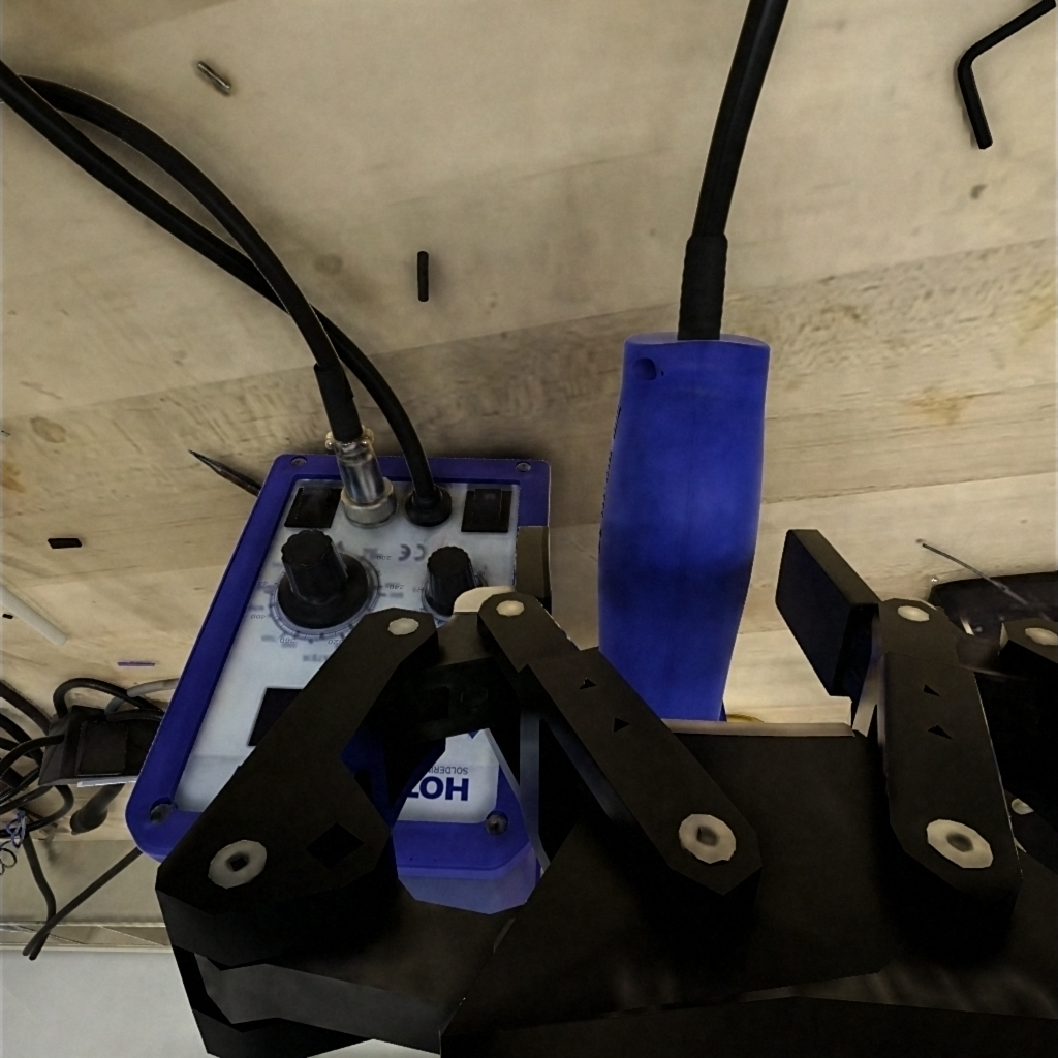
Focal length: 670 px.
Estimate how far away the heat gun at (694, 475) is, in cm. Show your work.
Physical size ≈ 3.4 cm
Edge pixels: (607, 466), (761, 483)
Size in the image = √((761 − 607)² + (483 − 466)²) = 155 px
Depth = focal length × physical size / size in the image = 670 × 3.4 / 155 = 14.7 cm
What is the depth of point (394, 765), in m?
0.115
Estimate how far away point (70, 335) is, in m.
0.214
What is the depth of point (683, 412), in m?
0.140
